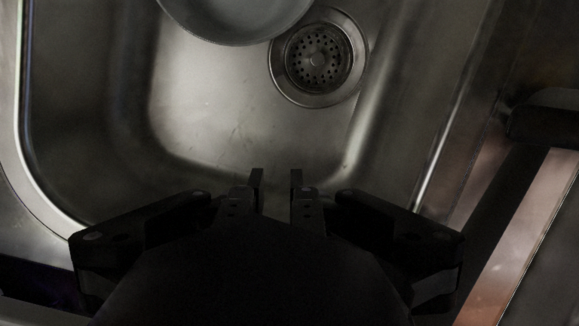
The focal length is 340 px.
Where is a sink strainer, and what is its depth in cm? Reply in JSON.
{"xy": [308, 69], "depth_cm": 43.9}
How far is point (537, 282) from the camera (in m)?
0.297
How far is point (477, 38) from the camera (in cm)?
26.1
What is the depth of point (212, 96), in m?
0.424
